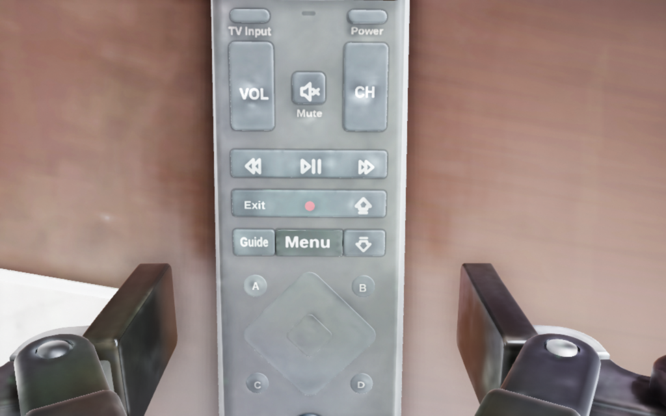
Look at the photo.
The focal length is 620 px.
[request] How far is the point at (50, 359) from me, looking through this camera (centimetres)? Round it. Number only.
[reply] 10
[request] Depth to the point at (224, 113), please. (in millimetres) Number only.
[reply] 140
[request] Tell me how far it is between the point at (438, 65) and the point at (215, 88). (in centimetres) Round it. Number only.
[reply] 5
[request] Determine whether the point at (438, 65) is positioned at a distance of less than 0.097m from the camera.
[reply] no
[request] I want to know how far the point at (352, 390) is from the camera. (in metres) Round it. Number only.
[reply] 0.16
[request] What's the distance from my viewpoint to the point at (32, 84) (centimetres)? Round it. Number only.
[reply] 15
